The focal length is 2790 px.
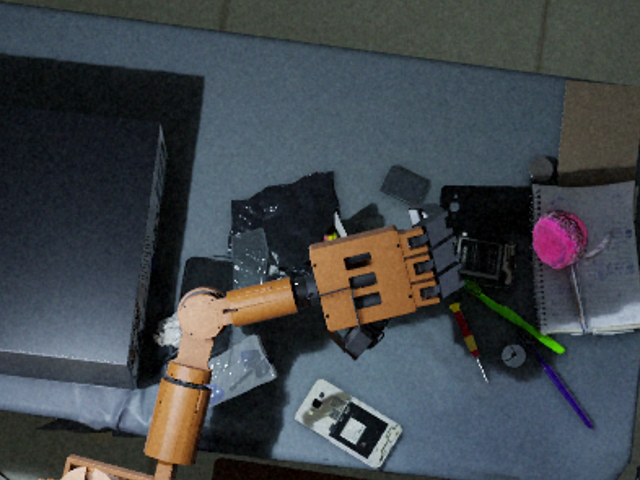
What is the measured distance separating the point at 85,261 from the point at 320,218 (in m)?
0.38

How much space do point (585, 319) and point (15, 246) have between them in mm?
831

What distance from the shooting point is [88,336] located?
3.89 metres

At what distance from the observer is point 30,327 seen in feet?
12.76

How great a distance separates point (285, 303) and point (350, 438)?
338mm

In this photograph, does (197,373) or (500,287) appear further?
(500,287)

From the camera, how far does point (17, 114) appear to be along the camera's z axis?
396.8cm

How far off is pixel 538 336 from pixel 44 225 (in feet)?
2.41

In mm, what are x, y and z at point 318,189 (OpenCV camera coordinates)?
(-2, -74, 4112)

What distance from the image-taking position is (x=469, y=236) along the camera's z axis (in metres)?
4.10

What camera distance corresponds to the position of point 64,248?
12.858 ft

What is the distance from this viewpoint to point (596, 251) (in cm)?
407.8

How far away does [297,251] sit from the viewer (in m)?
4.05

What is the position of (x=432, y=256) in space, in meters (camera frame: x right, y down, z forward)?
(0.152, 0.022, 3.780)

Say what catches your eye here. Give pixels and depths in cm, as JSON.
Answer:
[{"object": "pink round-headed stick", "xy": [567, 231], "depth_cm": 402.2}, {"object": "spiral notebook", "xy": [608, 314], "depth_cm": 405.7}, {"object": "open phone", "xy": [363, 423], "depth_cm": 403.4}, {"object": "black plastic bag", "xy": [298, 225], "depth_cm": 407.2}]

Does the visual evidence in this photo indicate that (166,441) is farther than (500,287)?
No

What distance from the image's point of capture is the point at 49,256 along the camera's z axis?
391.6cm

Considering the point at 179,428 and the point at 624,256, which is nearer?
the point at 179,428
